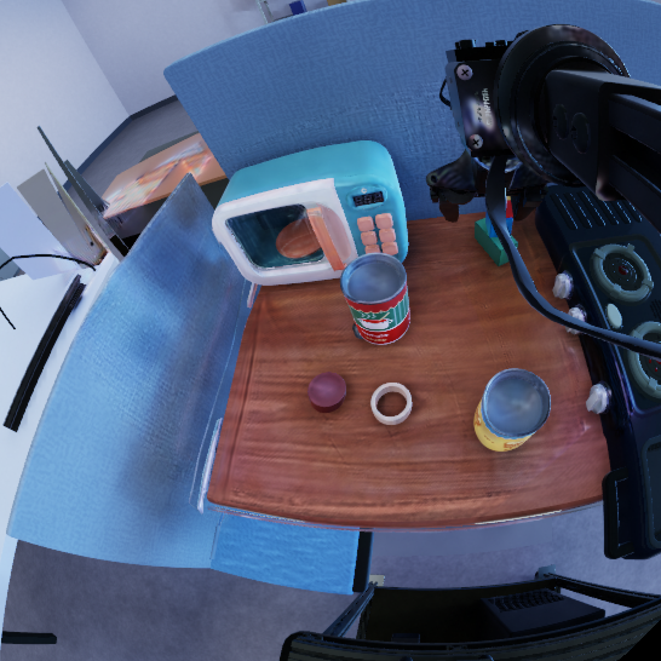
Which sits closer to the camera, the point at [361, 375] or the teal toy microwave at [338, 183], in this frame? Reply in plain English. Looking at the point at [361, 375] and the teal toy microwave at [338, 183], the camera sits closer to the teal toy microwave at [338, 183].
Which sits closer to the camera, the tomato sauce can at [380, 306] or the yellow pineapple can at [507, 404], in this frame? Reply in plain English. Looking at the tomato sauce can at [380, 306] and the yellow pineapple can at [507, 404], the camera sits closer to the yellow pineapple can.
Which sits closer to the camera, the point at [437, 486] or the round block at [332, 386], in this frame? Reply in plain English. Looking at the point at [437, 486] and the round block at [332, 386], the camera sits closer to the point at [437, 486].
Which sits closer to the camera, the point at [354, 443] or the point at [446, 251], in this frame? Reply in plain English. Looking at the point at [354, 443] and the point at [446, 251], the camera sits closer to the point at [354, 443].
